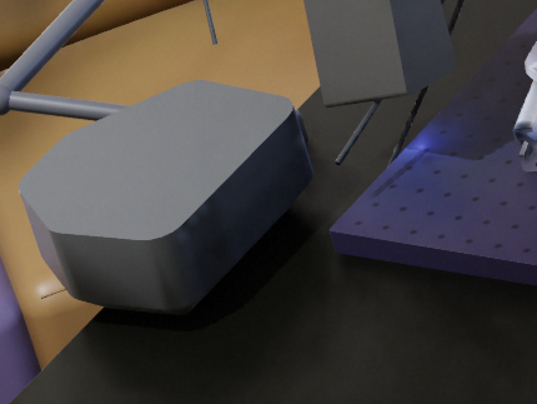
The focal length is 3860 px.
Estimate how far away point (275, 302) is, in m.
2.942
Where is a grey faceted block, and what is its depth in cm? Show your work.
Position in the image: (165, 212)
Endpoints: (43, 260), (305, 145)
Size in pixels = sqrt((305 - 43)^2 + (260 - 145)^2) = 286 px
Real size: about 22.3 cm
Distance from the camera = focal length * real size / size in pixels = 3860 * 22.3 / 286 = 301.0 cm
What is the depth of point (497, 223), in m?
2.914
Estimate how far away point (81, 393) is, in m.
2.907
